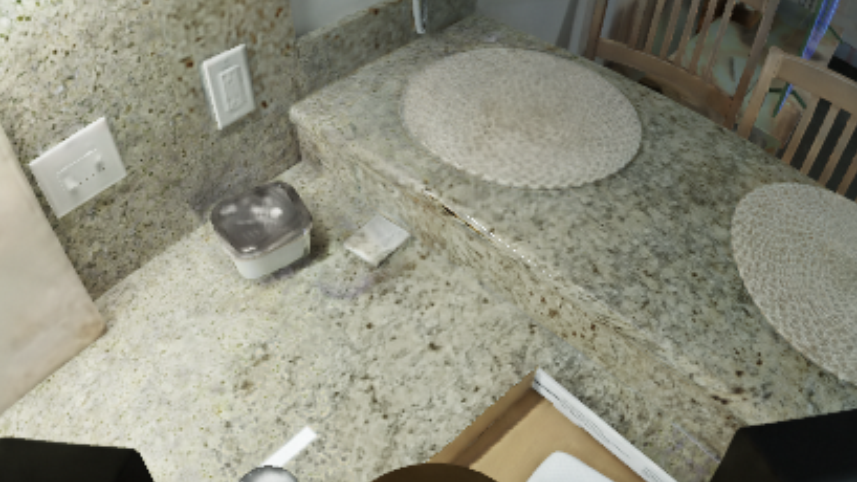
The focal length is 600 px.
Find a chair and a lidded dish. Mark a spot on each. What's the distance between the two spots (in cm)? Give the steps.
Chair: at (696, 82), depth ≈ 140.2 cm
Lidded dish: at (252, 229), depth ≈ 83.2 cm
Offset across the image ≈ 108.9 cm
Depth offset = 140.2 - 83.2 = 57.0 cm
Distance = √(offset across the image² + depth offset²) = √(108.9² + 57.0²) = 122.9 cm
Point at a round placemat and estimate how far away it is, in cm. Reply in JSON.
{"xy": [501, 101], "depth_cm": 93.0}
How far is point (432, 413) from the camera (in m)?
0.717
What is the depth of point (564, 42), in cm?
155.1
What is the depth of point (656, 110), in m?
0.932
